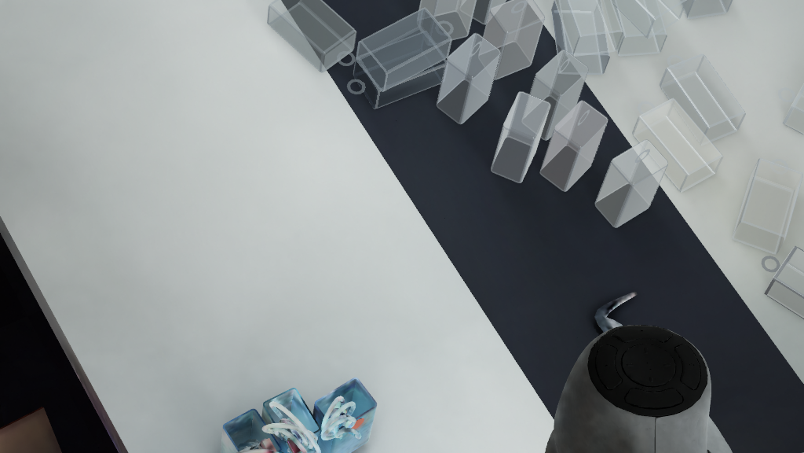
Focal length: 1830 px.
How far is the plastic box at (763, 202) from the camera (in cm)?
168.6
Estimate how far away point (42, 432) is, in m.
1.634
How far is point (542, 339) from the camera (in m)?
1.544
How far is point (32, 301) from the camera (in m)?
2.243
